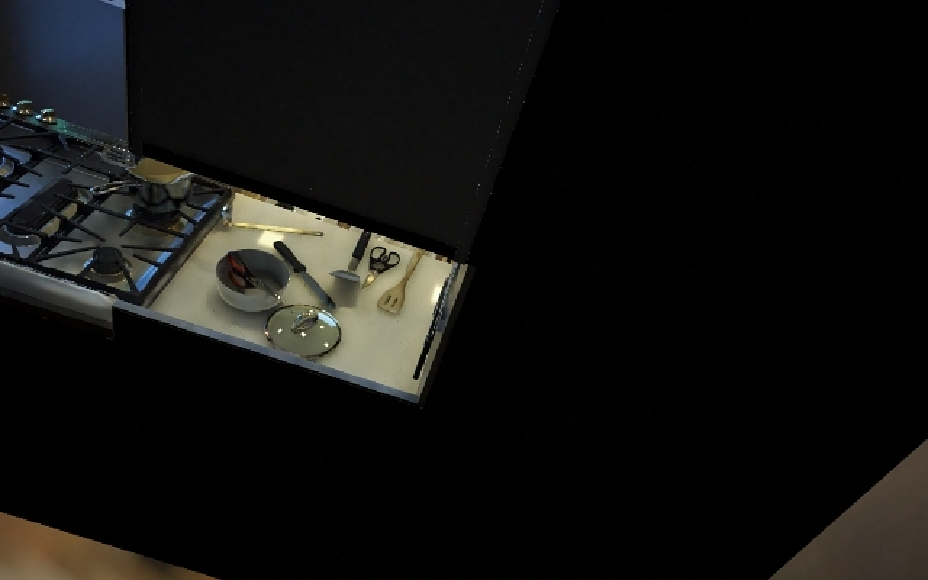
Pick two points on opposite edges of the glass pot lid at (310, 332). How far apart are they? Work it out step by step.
True size: about 18.2 cm
Edge pixels: (267, 319), (339, 342)
Apparent size = sqrt((339 - 267)^2 + (342 - 319)^2) = 76 px
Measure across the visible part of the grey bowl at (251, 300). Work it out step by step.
True size: about 15.4 cm
Edge pixels: (216, 270), (263, 310)
Apparent size = sqrt((263 - 216)^2 + (310 - 270)^2) = 62 px
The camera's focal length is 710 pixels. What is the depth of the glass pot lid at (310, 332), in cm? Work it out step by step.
Distance from the camera = focal length * true size / apparent size = 710 * 18.2 / 76 = 170.0 cm
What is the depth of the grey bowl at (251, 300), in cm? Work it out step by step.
Distance from the camera = focal length * true size / apparent size = 710 * 15.4 / 62 = 176.4 cm
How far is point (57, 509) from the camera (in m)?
2.041
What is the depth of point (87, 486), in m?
1.938
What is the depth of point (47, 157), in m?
1.926
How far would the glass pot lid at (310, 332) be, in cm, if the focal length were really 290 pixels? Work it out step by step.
Distance from the camera = focal length * true size / apparent size = 290 * 18.2 / 76 = 69.4 cm
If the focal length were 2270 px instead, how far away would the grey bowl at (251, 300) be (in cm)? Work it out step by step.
Distance from the camera = focal length * true size / apparent size = 2270 * 15.4 / 62 = 563.8 cm
